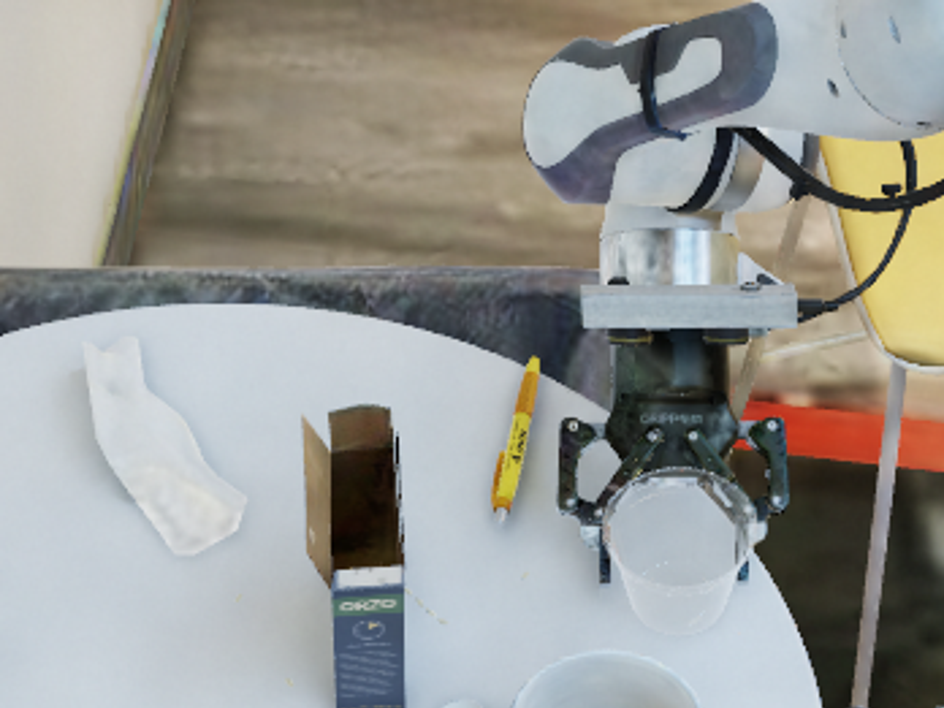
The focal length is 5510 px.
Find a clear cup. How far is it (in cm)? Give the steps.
Pixel: (693, 568)
Opposite edges: (637, 612), (707, 472)
Size in pixels = √((707 - 637)² + (612 - 472)²) = 157 px
Actual size ≈ 9.8 cm
Depth = focal length × actual size / size in pixels = 5510 × 9.8 / 157 = 343.9 cm
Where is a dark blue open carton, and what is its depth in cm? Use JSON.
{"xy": [356, 527], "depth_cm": 342.8}
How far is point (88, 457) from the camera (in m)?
3.511
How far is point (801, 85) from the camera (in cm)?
317.8
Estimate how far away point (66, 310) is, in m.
4.010
